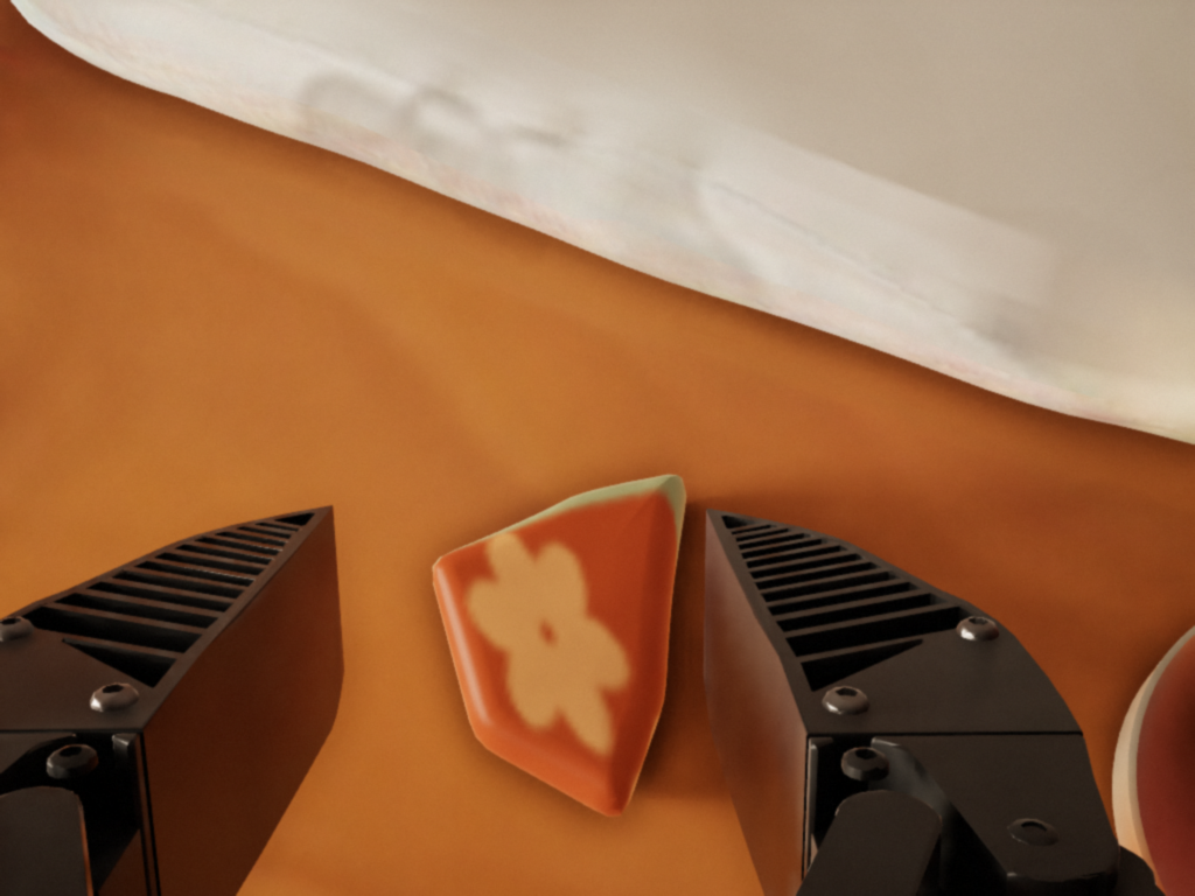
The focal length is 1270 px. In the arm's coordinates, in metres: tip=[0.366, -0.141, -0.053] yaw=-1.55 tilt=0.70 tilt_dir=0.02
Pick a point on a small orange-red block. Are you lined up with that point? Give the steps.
Small orange-red block: pixel (599, 629)
Going straight down, the gripper lands at: (528, 632)
Error right in the image ~ 0.010 m
Error up in the image ~ 0.001 m
Image right, in the arm's axes = (cos(yaw), sin(yaw)) = (cos(-1.55), sin(-1.55)) = (0.021, -1.000)
Image up, in the arm's axes = (-sin(yaw), cos(yaw)) = (1.000, 0.021)
Move = error right * image right + error up * image up = 0.010 * (0.021, -1.000) + 0.001 * (1.000, 0.021) = (0.001, -0.010) m
New position = tip + move = (0.366, -0.141) + (0.001, -0.010) = (0.367, -0.151) m
Distance to move = sqrt(0.001**2 + (-0.010)**2) = 0.010 m
Lined up (within 0.02 m)? 0.010 < 0.02, so yes
